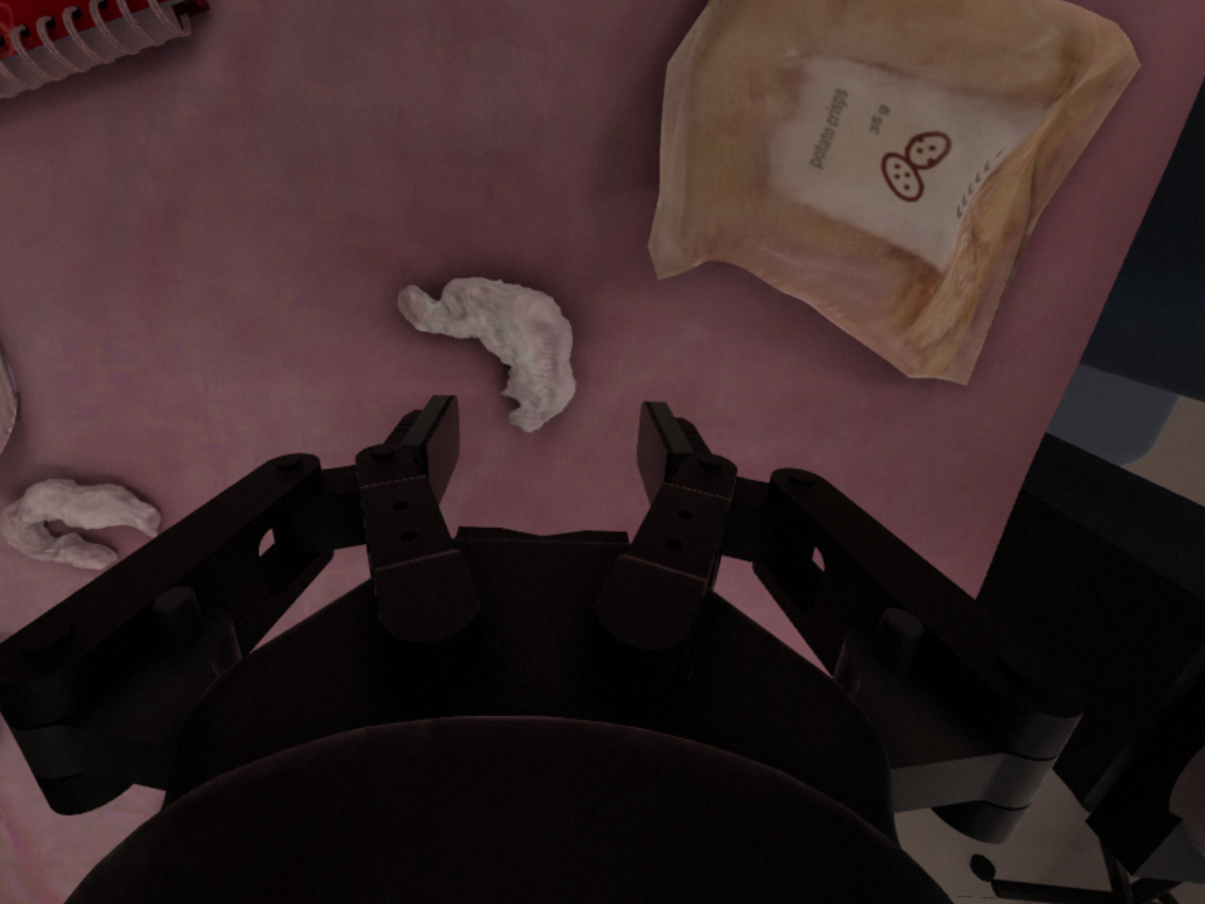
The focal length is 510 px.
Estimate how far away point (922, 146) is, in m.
0.138
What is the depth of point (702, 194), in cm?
14.5
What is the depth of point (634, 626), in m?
0.060
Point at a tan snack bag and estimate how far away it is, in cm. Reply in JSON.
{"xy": [937, 139], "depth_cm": 13.8}
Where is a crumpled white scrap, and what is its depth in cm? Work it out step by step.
Position in the image: (540, 323)
Edge pixels: (450, 280), (570, 399)
Apparent span = sqrt((570 - 450)^2 + (399 - 280)^2) = 169 px
Actual span: about 6.1 cm
Distance from the camera = focal length * actual span / apparent span = 510 * 6.1 / 169 = 18.4 cm
